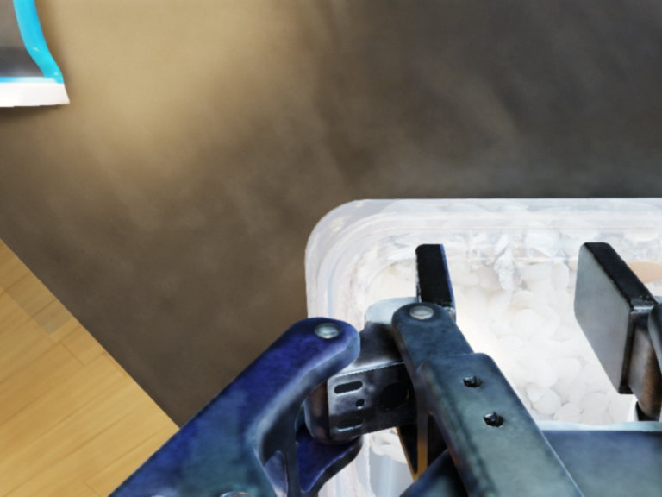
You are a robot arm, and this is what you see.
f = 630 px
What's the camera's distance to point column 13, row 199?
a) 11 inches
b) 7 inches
a
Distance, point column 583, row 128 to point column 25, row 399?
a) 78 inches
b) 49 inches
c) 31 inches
b
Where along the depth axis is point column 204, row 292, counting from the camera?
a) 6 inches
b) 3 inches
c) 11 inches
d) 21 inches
c
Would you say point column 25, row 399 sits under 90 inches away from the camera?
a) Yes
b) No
a
